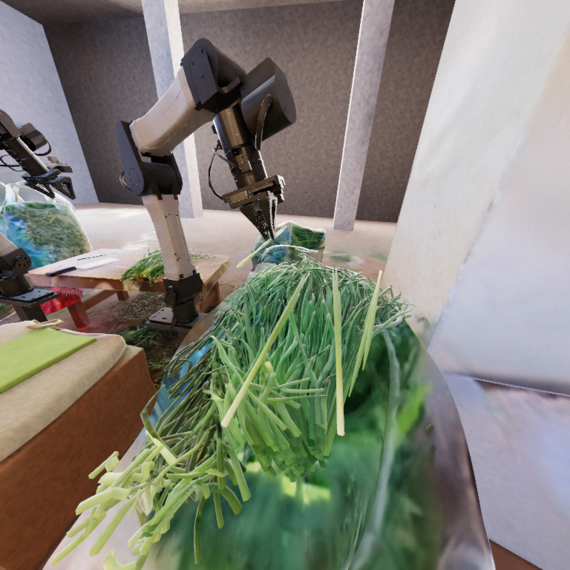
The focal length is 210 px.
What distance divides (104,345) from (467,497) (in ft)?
2.344

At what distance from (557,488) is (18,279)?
149.0 cm

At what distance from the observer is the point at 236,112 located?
30.7cm

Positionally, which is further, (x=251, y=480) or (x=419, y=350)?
(x=419, y=350)

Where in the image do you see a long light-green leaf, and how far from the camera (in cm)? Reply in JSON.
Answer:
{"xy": [232, 410], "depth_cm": 16.0}

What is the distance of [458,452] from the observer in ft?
0.692

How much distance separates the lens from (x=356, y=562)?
0.187 m

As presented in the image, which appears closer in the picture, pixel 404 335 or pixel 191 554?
pixel 191 554

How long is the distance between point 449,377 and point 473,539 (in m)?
0.318

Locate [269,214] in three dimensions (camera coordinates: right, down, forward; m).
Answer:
(-0.027, -0.122, 0.355)

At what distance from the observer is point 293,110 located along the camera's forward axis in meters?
0.300

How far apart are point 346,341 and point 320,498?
0.529ft

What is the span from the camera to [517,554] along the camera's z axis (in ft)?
1.462

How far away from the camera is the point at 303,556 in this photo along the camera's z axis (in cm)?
17.9

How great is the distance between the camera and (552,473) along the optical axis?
1.318 ft

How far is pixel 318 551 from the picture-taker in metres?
0.181

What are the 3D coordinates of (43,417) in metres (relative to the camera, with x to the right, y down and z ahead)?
(-0.453, 0.248, 0.386)
